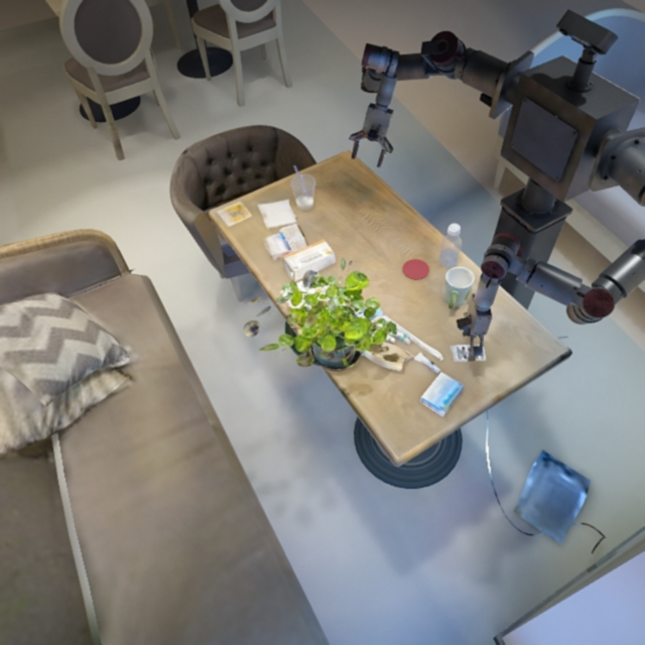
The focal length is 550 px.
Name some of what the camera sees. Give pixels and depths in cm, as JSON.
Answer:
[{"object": "clear plastic water bottle", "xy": [450, 248], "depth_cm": 175.5}, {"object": "flat white medicine box", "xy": [277, 240], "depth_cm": 192.5}, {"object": "blue packet", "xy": [556, 510], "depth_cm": 202.0}, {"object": "green potted plant", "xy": [340, 335], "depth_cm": 158.3}, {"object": "grey chevron cushion", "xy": [56, 340], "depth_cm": 176.5}]

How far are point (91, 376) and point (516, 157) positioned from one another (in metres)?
1.537

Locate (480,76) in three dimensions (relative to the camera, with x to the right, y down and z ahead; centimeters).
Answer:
(48.0, -75.0, 166.9)

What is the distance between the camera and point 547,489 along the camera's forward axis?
2.068 metres

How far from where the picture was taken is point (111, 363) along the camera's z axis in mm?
1883

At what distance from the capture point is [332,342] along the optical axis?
1.408 metres

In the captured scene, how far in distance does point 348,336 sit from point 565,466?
1260mm

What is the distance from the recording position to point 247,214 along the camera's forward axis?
6.705ft

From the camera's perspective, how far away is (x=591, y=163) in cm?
153.4

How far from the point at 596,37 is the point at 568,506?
155.9 centimetres

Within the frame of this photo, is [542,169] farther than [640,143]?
Yes

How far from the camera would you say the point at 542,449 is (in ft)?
7.150

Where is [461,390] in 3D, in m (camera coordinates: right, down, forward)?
(0.390, 0.192, 1.545)

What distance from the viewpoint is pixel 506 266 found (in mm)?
1310

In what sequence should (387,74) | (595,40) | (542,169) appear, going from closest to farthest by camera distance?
(595,40)
(542,169)
(387,74)

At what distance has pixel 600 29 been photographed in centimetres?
130.3

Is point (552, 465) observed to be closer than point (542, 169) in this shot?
No

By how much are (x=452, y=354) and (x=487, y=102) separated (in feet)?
2.619
